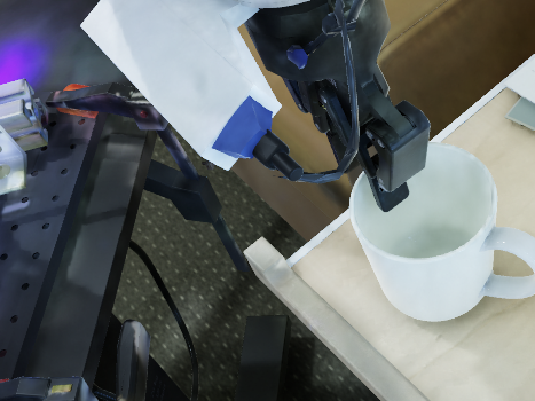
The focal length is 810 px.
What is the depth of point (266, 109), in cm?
34.8
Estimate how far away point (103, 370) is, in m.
0.723
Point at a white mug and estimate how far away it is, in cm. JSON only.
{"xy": [454, 218], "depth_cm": 58.0}
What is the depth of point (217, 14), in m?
0.375
